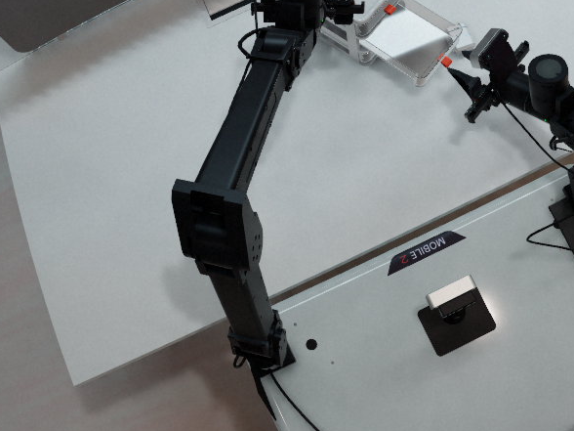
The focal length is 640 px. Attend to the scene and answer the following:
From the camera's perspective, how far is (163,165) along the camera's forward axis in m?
1.18

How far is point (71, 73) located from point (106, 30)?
116 mm

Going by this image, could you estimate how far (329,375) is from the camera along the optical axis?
40.56 inches

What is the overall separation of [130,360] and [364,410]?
1.370 ft

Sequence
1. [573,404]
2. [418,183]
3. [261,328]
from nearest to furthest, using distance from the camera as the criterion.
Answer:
1. [261,328]
2. [573,404]
3. [418,183]

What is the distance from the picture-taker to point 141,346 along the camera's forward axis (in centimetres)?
109.9

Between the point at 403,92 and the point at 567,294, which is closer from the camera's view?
the point at 567,294

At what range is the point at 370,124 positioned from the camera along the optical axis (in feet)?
3.70

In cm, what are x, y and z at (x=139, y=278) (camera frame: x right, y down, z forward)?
(-26.7, 11.2, 113.1)

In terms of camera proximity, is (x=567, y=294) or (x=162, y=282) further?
(x=162, y=282)

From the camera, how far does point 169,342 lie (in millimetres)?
1092

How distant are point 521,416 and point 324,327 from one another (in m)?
0.36

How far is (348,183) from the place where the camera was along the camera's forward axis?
110.7 cm

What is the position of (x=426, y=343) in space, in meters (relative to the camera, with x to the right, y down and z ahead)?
(0.224, 0.211, 1.015)

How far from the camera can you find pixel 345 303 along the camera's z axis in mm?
1055

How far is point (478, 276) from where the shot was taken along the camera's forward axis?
40.42 inches

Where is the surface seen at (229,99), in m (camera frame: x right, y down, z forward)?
(-0.110, -0.216, 1.186)

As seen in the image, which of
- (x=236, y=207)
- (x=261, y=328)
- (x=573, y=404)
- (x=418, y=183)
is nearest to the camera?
(x=236, y=207)

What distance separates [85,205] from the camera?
46.63 inches

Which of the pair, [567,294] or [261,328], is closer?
[261,328]

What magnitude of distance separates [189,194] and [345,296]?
0.46m

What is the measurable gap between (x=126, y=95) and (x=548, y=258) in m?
0.85

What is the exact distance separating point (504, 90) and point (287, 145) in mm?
398
